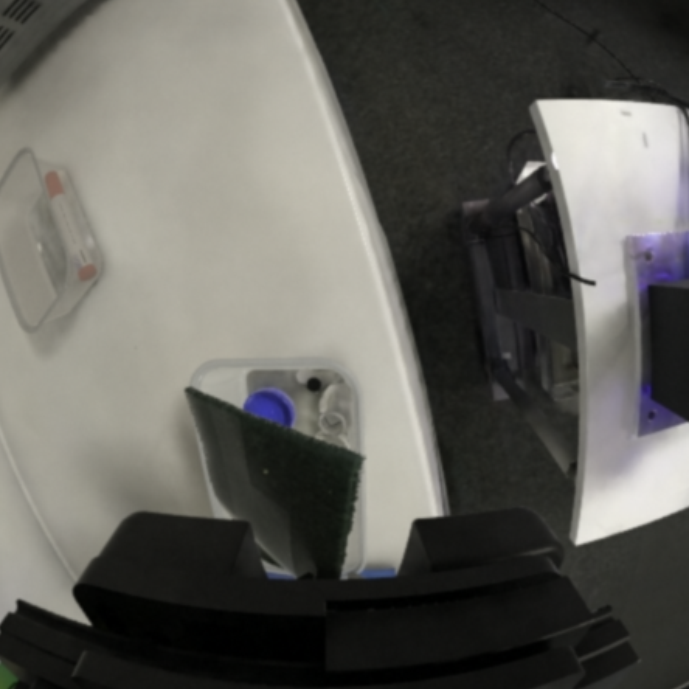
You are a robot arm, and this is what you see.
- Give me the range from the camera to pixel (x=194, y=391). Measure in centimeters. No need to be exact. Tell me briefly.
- Pixel (x=194, y=391) sits 18 centimeters from the camera.
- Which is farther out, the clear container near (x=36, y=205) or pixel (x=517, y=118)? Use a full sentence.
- In terms of distance to the camera, between the clear container near (x=36, y=205) and pixel (x=517, y=118) the larger belongs to pixel (x=517, y=118).
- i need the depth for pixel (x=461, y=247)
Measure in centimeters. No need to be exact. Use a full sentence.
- From the viewpoint of this photo, pixel (x=461, y=247) is 107 centimeters away.
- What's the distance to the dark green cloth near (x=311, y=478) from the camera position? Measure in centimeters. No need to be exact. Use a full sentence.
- From where the picture was taken, the dark green cloth near (x=311, y=478) is about 13 centimeters away.
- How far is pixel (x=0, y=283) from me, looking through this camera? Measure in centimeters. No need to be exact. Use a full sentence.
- Seen from the camera, pixel (x=0, y=283) lies at a depth of 32 centimeters.
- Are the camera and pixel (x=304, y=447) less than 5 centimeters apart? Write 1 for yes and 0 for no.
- 0
